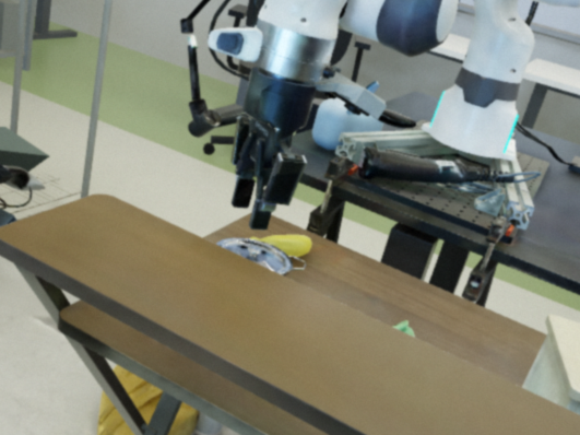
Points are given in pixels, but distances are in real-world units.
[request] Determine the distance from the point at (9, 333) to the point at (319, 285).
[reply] About 117.8 cm.
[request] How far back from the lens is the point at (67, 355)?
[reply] About 177.4 cm.
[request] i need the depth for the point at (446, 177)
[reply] About 116.0 cm.
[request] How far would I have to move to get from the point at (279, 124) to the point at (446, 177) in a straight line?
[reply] About 48.9 cm.
